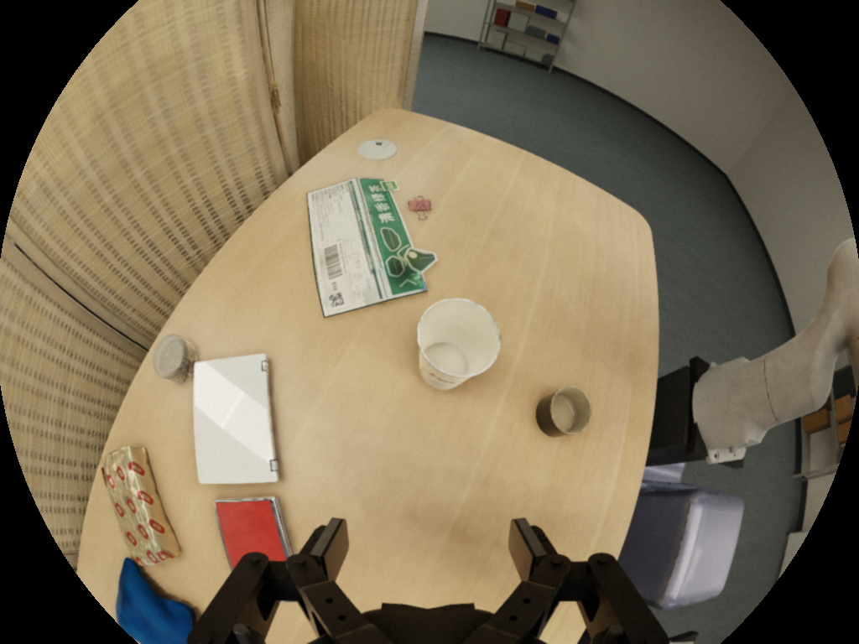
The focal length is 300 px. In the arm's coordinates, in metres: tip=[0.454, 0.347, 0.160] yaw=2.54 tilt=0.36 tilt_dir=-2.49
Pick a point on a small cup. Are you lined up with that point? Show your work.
Small cup: pixel (553, 421)
Going straight down, the gripper lands at: (411, 494)
Error right in the image ≈ 0.146 m
Error up in the image ≈ 0.071 m
Image right, in the arm's axes = (cos(yaw), sin(yaw)) = (cos(2.54), sin(2.54)) = (-0.824, 0.566)
Image up, in the arm's axes = (-sin(yaw), cos(yaw)) = (-0.566, -0.824)
Move = error right · image right + error up · image up = 0.146 · (-0.824, 0.566) + 0.071 · (-0.566, -0.824) = (-0.160, 0.024) m
Target = tip + move = (0.454, 0.347) + (-0.160, 0.024) = (0.294, 0.371) m
Length of the move = √((-0.160)² + 0.024²) = 0.162 m
Lined up (within 0.02 m)? 0.162 ≥ 0.02, so no
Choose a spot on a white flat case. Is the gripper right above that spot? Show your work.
White flat case: pixel (227, 447)
Going straight down, the gripper lands at: (411, 494)
Error right in the image ≈ -0.197 m
Error up in the image ≈ 0.031 m
Image right, in the arm's axes = (cos(yaw), sin(yaw)) = (cos(2.54), sin(2.54)) = (-0.824, 0.566)
Image up, in the arm's axes = (-sin(yaw), cos(yaw)) = (-0.566, -0.824)
Move = error right · image right + error up · image up = -0.197 · (-0.824, 0.566) + 0.031 · (-0.566, -0.824) = (0.145, -0.137) m
Target = tip + move = (0.454, 0.347) + (0.145, -0.137) = (0.599, 0.210) m
Length of the move = √(0.145² + (-0.137)²) = 0.199 m
Lined up (within 0.02 m)? 0.199 ≥ 0.02, so no
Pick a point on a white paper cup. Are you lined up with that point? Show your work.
White paper cup: pixel (455, 328)
Going straight down, the gripper lands at: (411, 494)
Error right in the image ≈ 0.042 m
Error up in the image ≈ 0.172 m
Image right, in the arm's axes = (cos(yaw), sin(yaw)) = (cos(2.54), sin(2.54)) = (-0.824, 0.566)
Image up, in the arm's axes = (-sin(yaw), cos(yaw)) = (-0.566, -0.824)
Move = error right · image right + error up · image up = 0.042 · (-0.824, 0.566) + 0.172 · (-0.566, -0.824) = (-0.132, -0.118) m
Target = tip + move = (0.454, 0.347) + (-0.132, -0.118) = (0.322, 0.229) m
Length of the move = √((-0.132)² + (-0.118)²) = 0.177 m
Lined up (within 0.02 m)? 0.177 ≥ 0.02, so no
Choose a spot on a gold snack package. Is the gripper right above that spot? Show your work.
Gold snack package: pixel (127, 474)
Going straight down, the gripper lands at: (411, 494)
Error right in the image ≈ -0.346 m
Error up in the image ≈ -0.038 m (measured parallel to the ground, though from here the point appears above the landing spot)
Image right, in the arm's axes = (cos(yaw), sin(yaw)) = (cos(2.54), sin(2.54)) = (-0.824, 0.566)
Image up, in the arm's axes = (-sin(yaw), cos(yaw)) = (-0.566, -0.824)
Move = error right · image right + error up · image up = -0.346 · (-0.824, 0.566) + (-0.038) · (-0.566, -0.824) = (0.307, -0.165) m
Target = tip + move = (0.454, 0.347) + (0.307, -0.165) = (0.761, 0.182) m
Length of the move = √(0.307² + (-0.165)²) = 0.349 m
Lined up (within 0.02 m)? 0.349 ≥ 0.02, so no
